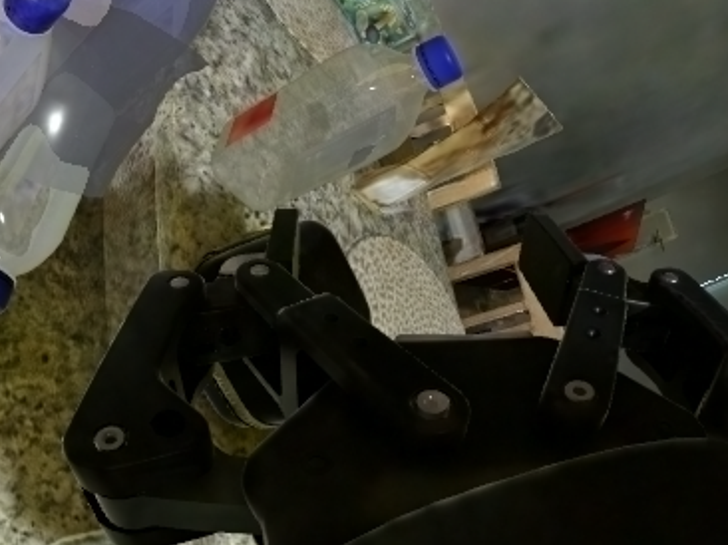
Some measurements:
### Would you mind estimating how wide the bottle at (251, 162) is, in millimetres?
Approximately 74 mm

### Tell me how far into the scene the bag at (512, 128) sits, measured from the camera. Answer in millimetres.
Approximately 529 mm

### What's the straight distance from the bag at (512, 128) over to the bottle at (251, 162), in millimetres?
Approximately 324 mm

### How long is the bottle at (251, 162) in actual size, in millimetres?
Approximately 154 mm

